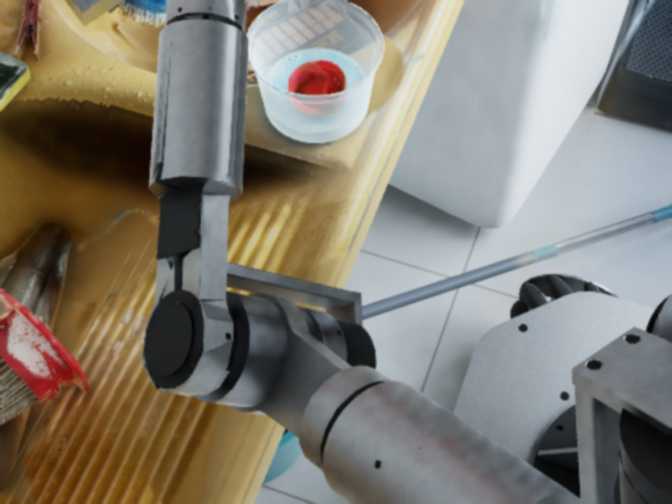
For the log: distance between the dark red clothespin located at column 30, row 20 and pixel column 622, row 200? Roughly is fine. Looks like 4ft.
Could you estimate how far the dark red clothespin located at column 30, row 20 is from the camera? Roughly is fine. 3ft, roughly.
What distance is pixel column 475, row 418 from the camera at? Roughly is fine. Close to 4ft.
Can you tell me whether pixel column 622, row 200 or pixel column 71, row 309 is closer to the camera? That would be pixel column 71, row 309.
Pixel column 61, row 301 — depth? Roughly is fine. Approximately 3ft.
